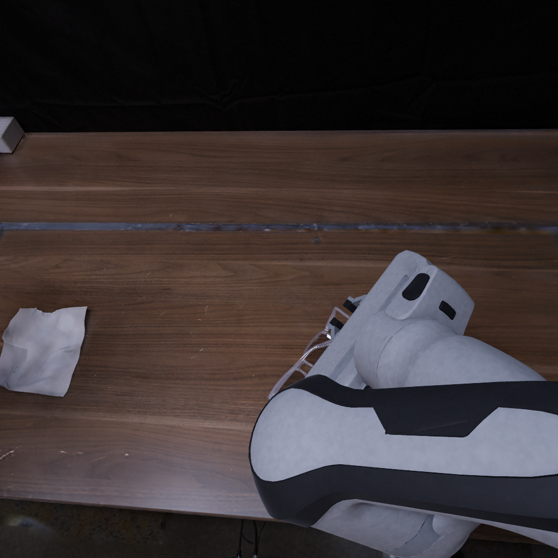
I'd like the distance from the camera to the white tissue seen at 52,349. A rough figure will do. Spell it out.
twenty-seven inches
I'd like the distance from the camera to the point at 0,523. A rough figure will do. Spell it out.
fifty-three inches
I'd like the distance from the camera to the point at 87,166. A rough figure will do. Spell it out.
thirty-six inches
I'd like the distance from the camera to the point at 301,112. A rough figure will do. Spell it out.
thirty-six inches
